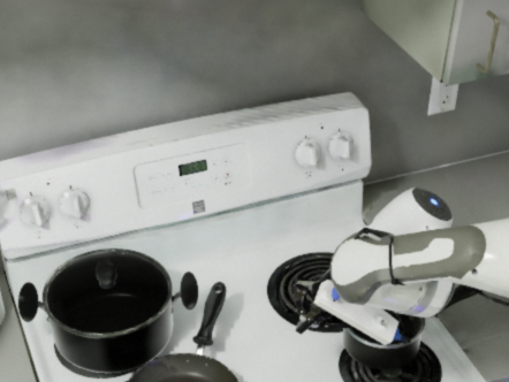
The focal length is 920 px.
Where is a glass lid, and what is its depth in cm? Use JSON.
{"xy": [88, 300], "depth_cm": 161.1}
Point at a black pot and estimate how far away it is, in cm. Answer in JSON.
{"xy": [113, 351], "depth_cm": 160.4}
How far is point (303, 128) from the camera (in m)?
1.813
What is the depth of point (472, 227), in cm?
111.9
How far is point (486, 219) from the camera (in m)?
2.030
